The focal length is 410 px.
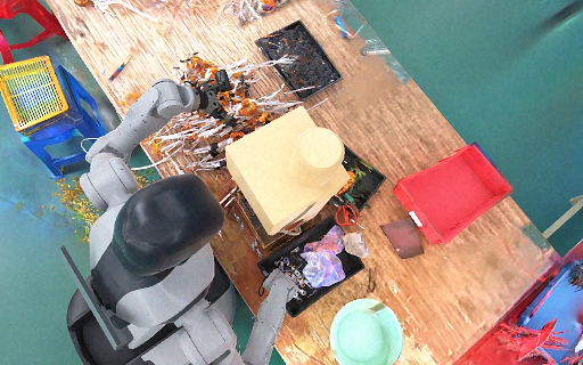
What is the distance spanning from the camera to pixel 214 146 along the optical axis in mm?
1681

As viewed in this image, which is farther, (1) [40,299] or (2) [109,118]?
(2) [109,118]

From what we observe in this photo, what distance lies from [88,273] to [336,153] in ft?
5.95

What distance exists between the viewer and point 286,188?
1.12m

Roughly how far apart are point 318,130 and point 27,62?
64.45 inches

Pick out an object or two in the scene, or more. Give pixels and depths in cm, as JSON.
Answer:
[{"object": "dark brown board", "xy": [410, 246], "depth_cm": 172.4}, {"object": "tan machine", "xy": [276, 169], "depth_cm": 112.7}, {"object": "blue stool", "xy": [81, 120], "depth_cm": 197.4}, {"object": "red crate", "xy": [469, 191], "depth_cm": 183.7}, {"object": "pale green basin", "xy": [366, 331], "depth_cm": 161.8}]

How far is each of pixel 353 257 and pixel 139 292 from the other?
0.94m

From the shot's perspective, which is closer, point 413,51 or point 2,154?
point 2,154

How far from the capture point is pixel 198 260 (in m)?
1.04

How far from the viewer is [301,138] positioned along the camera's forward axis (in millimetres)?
1007

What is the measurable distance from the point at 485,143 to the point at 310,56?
1.49 meters

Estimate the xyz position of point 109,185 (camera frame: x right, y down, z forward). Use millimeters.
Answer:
(-473, 7, 1071)

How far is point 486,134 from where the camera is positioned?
8.981ft

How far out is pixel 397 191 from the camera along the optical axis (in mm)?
1745

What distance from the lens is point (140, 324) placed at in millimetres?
1003

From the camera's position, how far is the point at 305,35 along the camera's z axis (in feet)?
6.38

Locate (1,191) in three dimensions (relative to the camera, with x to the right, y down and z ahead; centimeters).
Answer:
(-160.8, 4.7, 227.9)

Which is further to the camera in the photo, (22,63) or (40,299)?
(40,299)
